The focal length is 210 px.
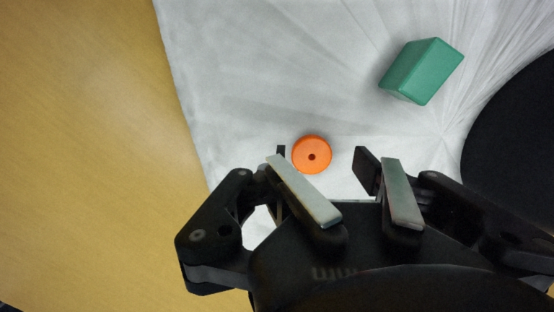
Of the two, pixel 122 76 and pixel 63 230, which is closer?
pixel 122 76

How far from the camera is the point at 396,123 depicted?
0.583ft

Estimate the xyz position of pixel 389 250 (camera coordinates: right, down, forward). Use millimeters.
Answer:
(39, 33, 71)

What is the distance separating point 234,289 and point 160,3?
318 millimetres

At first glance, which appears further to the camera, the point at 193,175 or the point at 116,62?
the point at 193,175

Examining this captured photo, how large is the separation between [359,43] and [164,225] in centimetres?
26.4

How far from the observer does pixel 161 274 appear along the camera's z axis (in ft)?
0.880

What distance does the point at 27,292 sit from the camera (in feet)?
0.948

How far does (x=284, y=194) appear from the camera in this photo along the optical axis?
0.309ft

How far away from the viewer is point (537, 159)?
0.140m

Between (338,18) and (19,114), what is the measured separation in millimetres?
285

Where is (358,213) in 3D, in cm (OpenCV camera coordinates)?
(3.5, 2.5, 8.9)

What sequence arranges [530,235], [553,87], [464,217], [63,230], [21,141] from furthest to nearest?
1. [63,230]
2. [21,141]
3. [553,87]
4. [464,217]
5. [530,235]

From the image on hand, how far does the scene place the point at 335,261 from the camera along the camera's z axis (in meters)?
0.068

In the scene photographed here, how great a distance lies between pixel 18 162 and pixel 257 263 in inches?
11.35

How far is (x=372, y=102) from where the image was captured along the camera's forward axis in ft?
0.560

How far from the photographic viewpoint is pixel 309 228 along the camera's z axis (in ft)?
0.243
